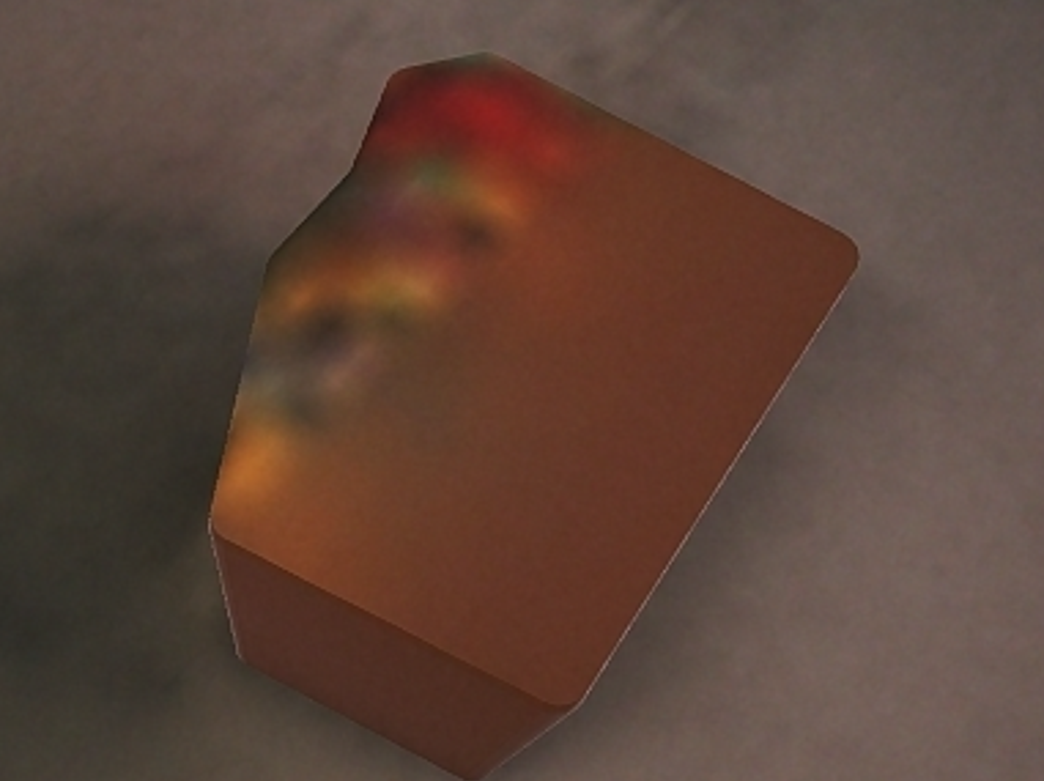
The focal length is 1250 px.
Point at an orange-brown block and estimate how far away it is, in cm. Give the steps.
Position in the image: (437, 308)
Edges: (293, 689), (648, 131)
Size in pixels = √((648 − 293)² + (689 − 131)²) = 661 px
Physical size ≈ 19.4 cm
Depth = focal length × physical size ÷ size in pixels = 1250 × 19.4 ÷ 661 = 36.7 cm
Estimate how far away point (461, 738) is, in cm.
34.3
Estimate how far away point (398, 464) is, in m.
0.33
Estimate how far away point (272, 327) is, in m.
0.35
